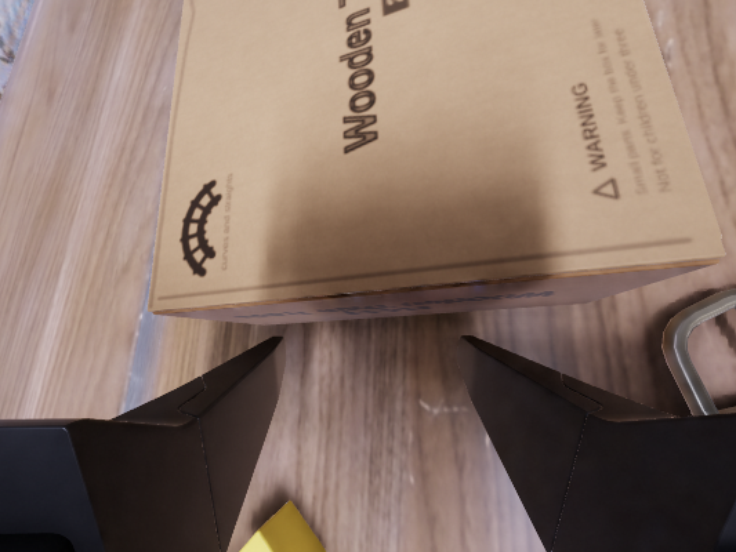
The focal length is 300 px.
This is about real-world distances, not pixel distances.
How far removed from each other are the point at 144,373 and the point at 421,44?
0.698 ft

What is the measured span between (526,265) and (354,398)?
0.101 metres

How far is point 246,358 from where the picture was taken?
0.266 feet

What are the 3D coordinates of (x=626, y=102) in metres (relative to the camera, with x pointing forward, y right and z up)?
(0.071, 0.057, 0.039)

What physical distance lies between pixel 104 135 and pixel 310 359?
255 millimetres

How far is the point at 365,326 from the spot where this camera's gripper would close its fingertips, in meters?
0.038

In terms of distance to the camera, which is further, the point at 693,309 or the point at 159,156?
the point at 159,156

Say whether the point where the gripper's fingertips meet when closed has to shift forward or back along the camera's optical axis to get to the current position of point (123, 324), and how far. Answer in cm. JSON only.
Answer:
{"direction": "forward", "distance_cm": 7.9}

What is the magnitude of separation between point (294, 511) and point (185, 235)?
0.414 ft

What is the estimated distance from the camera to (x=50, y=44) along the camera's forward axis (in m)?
0.289

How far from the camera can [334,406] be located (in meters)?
0.141

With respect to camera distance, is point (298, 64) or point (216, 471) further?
point (298, 64)

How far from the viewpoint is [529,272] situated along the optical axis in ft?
0.225

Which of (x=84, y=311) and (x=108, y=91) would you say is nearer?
(x=84, y=311)

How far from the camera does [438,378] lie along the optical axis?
132mm

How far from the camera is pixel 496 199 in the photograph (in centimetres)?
7.4

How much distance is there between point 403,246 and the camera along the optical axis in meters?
0.077

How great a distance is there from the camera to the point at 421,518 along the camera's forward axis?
4.84 inches

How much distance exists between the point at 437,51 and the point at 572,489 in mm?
110

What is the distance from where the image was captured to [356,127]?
0.291 ft

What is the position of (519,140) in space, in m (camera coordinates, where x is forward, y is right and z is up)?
(0.075, 0.036, 0.033)

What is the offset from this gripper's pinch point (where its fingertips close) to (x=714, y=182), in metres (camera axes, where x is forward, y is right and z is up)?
(0.014, 0.129, 0.062)

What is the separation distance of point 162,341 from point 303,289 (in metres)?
0.145

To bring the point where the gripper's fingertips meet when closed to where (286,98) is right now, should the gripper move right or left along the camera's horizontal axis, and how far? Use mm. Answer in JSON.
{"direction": "left", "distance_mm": 28}

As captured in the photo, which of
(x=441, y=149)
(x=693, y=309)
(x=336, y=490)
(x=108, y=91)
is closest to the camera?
(x=441, y=149)

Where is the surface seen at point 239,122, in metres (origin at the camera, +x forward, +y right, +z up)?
(0.102, -0.045, 0.053)

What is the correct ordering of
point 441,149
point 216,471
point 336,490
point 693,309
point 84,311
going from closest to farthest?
1. point 216,471
2. point 441,149
3. point 693,309
4. point 336,490
5. point 84,311
